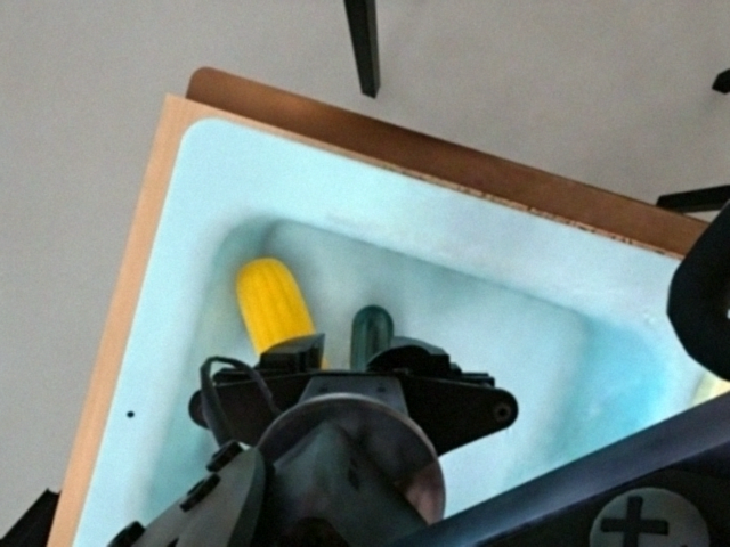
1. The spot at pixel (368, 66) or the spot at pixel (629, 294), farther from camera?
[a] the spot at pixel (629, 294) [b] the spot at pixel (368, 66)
b
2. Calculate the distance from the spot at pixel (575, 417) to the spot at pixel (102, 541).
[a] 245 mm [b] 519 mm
a
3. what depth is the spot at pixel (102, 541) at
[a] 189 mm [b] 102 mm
a
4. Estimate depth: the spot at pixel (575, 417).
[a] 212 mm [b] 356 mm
a
